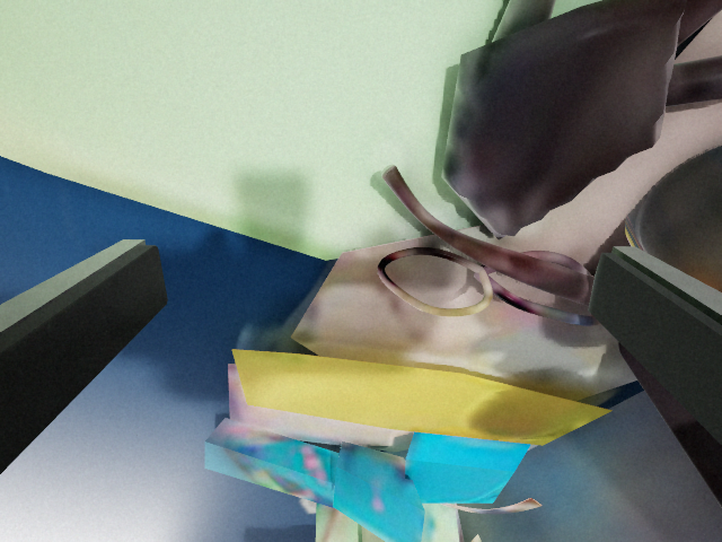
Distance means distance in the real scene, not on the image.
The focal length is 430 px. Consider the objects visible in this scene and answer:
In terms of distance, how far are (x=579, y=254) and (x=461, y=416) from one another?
0.148 m

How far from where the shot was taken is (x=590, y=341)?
235mm

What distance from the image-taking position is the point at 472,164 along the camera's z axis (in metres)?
0.140

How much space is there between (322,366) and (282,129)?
13.6 cm

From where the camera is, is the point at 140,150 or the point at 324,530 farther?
the point at 324,530

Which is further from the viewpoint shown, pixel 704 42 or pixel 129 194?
pixel 129 194

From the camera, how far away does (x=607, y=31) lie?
10.5cm

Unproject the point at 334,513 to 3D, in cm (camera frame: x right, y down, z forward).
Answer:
(-2.5, 22.7, 40.1)

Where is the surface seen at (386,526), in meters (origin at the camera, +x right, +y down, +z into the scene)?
(0.018, 0.177, 0.296)

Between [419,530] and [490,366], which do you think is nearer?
[490,366]

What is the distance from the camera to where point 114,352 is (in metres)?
0.067

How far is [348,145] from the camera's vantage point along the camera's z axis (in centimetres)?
15.4

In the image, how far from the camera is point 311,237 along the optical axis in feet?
0.617

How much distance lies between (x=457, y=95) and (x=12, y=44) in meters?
0.137

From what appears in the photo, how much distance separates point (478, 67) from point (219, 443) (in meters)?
0.274

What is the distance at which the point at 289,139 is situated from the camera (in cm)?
15.3

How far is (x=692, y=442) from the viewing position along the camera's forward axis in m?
0.201
